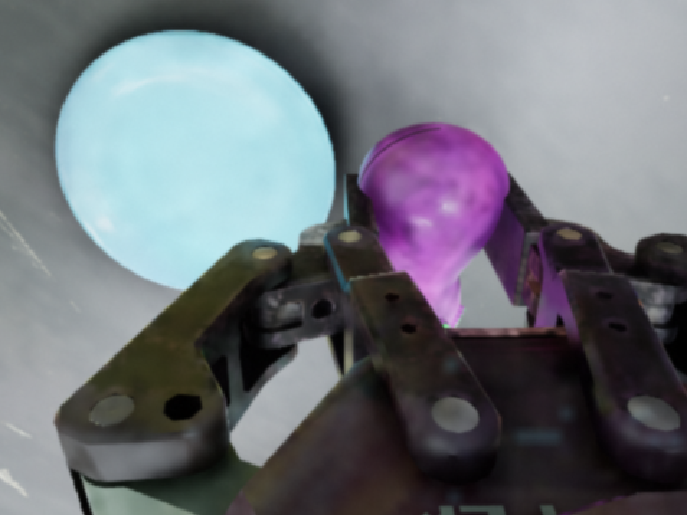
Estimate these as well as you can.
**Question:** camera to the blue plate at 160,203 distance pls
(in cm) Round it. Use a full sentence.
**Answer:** From the lens, the blue plate at 160,203 is about 22 centimeters away.

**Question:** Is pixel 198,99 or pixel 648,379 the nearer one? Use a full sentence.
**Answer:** Between pixel 198,99 and pixel 648,379, the lens is nearest to pixel 648,379.

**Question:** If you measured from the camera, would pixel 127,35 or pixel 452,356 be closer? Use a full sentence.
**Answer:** Between pixel 127,35 and pixel 452,356, the lens is nearest to pixel 452,356.

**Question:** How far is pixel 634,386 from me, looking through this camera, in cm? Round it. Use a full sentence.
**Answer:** In this image, the depth of pixel 634,386 is roughly 8 centimeters.

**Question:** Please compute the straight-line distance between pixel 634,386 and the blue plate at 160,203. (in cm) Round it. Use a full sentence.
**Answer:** In the real scene, pixel 634,386 and the blue plate at 160,203 are separated by 18 centimeters, point to point.

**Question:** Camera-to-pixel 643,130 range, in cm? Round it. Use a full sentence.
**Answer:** The depth at pixel 643,130 is 22 centimeters.

